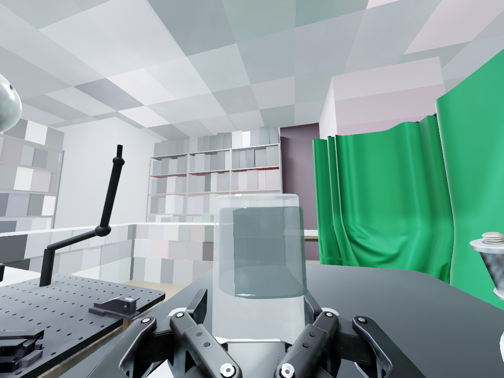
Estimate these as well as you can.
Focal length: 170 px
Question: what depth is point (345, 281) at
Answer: By my estimate, point (345, 281) is 47.7 centimetres from the camera.

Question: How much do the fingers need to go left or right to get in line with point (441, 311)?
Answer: The side-to-side move that centers the gripper on point (441, 311) is 37.7 centimetres right.

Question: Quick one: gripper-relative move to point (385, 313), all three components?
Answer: For the jaws to reach point (385, 313), they need to travel 26.0 centimetres right, 11.8 centimetres down and 17.8 centimetres forward.

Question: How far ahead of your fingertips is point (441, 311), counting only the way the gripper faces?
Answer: Moving straight along its axis, the tool tip reaches the level of point (441, 311) after 18.3 centimetres.

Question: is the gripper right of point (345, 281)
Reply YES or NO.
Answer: NO

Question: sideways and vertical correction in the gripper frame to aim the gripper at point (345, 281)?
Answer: Aligning the claw with point (345, 281) in the gripper's own frame takes 26.7 centimetres right and 11.7 centimetres down.

